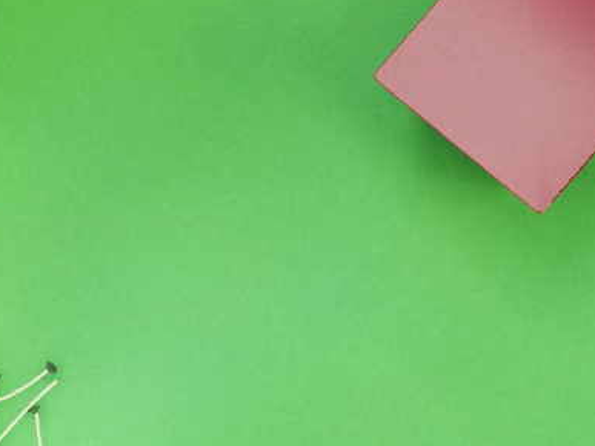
The scene depth at point column 332, row 432 is 808 mm.
Of point column 581, row 242 and point column 477, row 82, the one nearer the lens is point column 477, row 82.
The image puts point column 123, row 397 at a depth of 833 mm.
